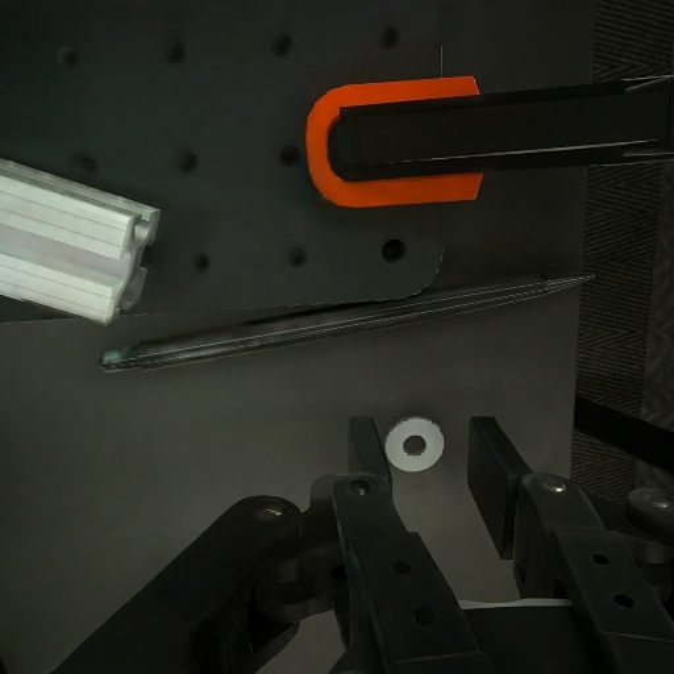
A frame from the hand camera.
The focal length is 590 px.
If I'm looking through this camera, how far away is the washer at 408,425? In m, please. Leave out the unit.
0.180
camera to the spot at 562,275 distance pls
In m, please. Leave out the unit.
0.164
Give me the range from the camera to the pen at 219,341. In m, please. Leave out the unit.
0.164
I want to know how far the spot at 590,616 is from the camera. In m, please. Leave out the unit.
0.084
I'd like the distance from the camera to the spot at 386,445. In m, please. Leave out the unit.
0.181
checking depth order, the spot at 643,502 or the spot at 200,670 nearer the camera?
spot at 200,670
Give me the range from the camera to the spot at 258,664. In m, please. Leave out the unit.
0.109
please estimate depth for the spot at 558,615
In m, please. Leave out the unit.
0.092
